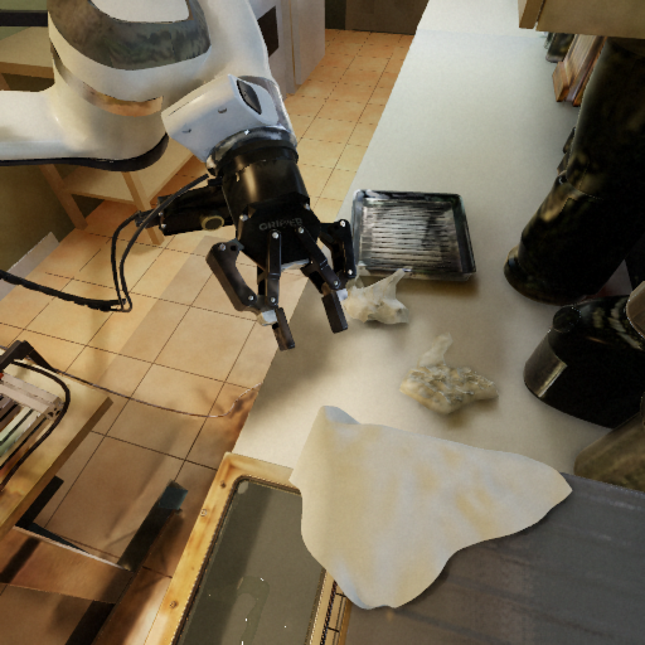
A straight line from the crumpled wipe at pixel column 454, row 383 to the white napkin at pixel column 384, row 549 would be 411 millimetres long.
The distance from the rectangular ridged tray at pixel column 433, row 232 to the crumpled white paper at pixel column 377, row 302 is 261 millimetres.
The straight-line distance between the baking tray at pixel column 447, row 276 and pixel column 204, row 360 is 1309 millimetres.
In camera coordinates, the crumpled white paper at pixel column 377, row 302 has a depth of 768 millimetres.
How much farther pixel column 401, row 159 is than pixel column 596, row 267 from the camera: 425 millimetres.
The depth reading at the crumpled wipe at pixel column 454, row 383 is 666 millimetres.
